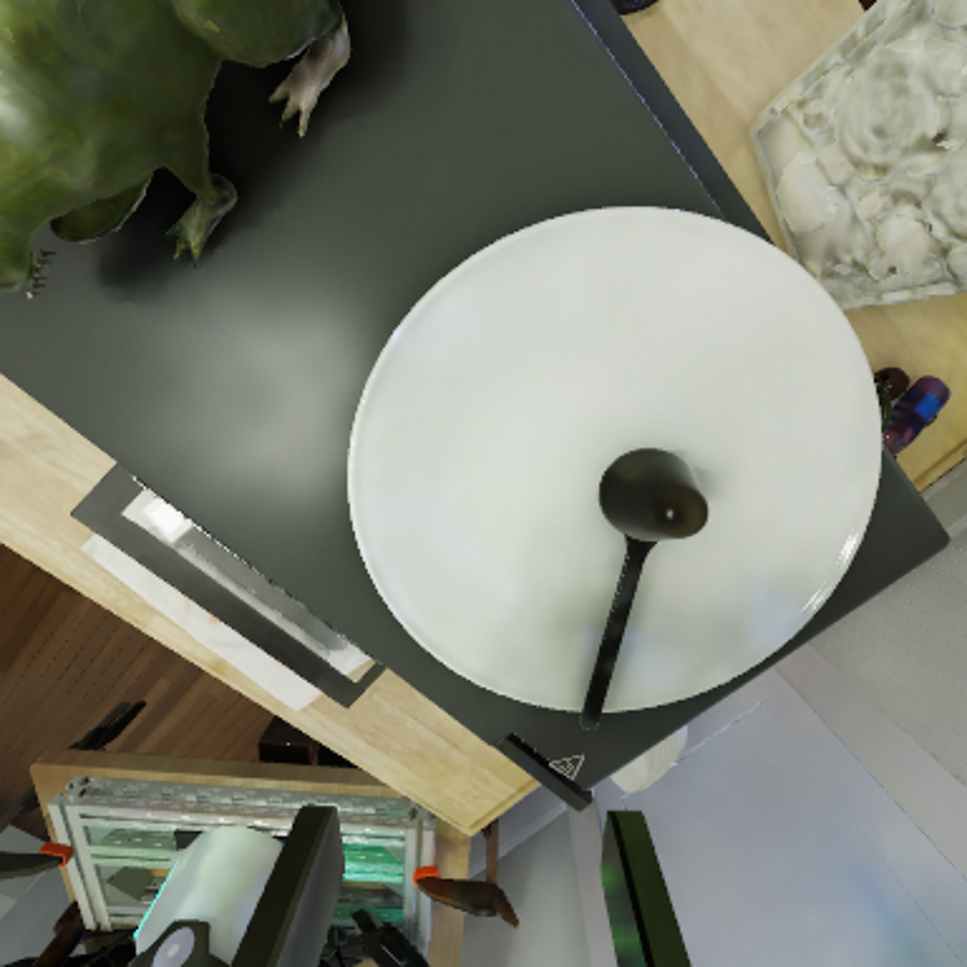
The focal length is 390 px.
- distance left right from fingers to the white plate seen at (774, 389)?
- right by 96 mm
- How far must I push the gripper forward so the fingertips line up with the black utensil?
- 58 mm
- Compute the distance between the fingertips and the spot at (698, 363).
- 142 mm
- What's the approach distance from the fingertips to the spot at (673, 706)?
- 82 mm
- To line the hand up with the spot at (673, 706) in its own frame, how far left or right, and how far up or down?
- right by 87 mm, then down by 58 mm
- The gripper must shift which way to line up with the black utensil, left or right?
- right
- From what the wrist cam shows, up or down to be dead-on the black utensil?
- up
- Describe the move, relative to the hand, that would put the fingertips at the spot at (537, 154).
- right by 18 mm, then up by 156 mm, then forward by 85 mm
